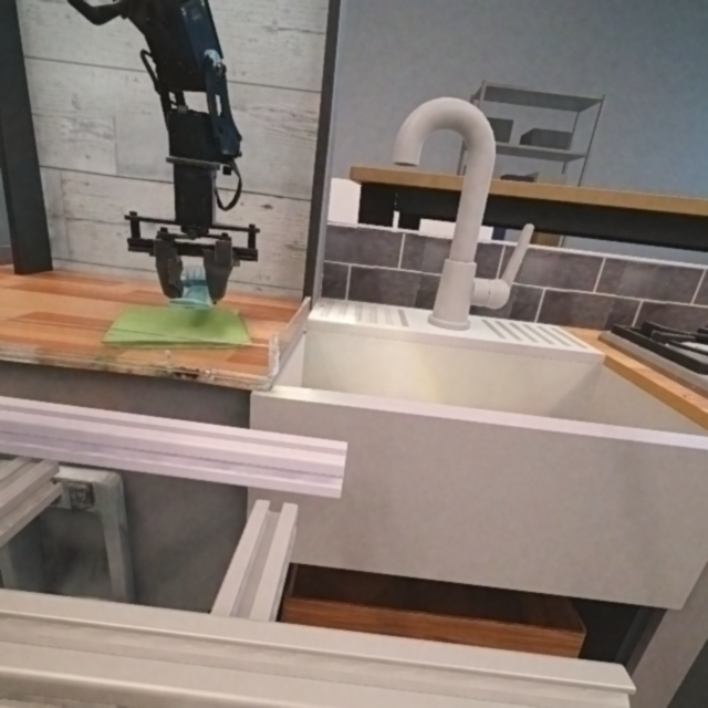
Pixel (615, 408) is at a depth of 0.39 m.
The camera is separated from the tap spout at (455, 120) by 0.37 m.
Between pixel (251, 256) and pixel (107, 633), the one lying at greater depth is pixel (251, 256).
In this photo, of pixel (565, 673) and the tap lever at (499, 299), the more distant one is the tap lever at (499, 299).
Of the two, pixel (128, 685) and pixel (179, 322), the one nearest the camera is pixel (128, 685).
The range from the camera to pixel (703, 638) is 0.33 m.
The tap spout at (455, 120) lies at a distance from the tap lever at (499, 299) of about 0.18 m.
